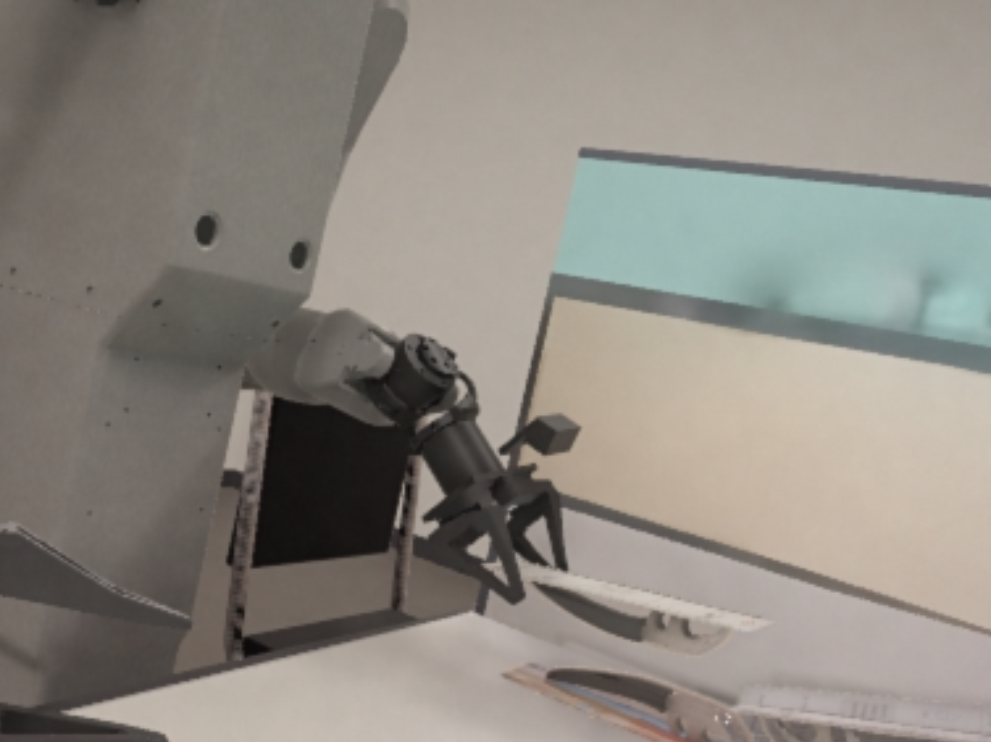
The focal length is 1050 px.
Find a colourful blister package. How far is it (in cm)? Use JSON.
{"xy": [705, 730], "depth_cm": 78.8}
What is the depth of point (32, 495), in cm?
88.2
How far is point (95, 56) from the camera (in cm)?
88.6
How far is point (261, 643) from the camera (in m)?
1.598
